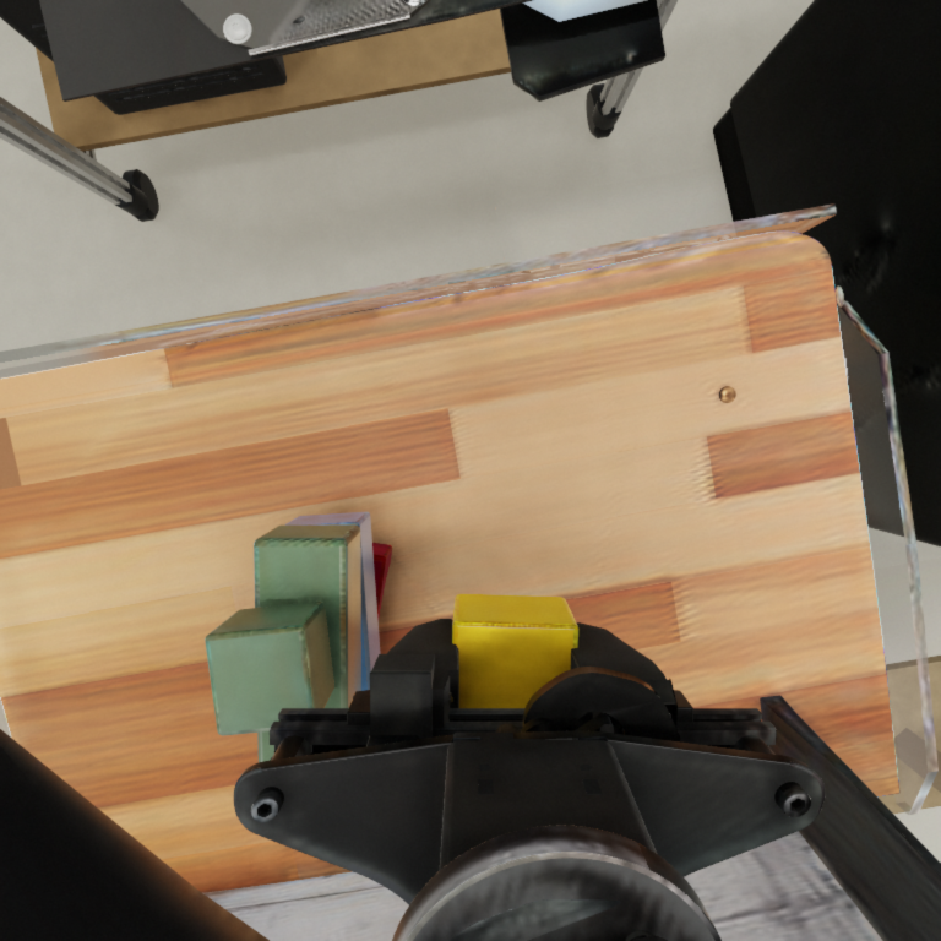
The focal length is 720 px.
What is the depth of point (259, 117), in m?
0.67
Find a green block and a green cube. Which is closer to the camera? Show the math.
Green block: pixel (315, 560), depth: about 23.1 cm
Green cube: pixel (271, 662), depth: about 20.3 cm
Compare the depths: 20.3 < 23.1
Closer: green cube
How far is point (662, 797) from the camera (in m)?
0.13
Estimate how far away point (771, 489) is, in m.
0.32
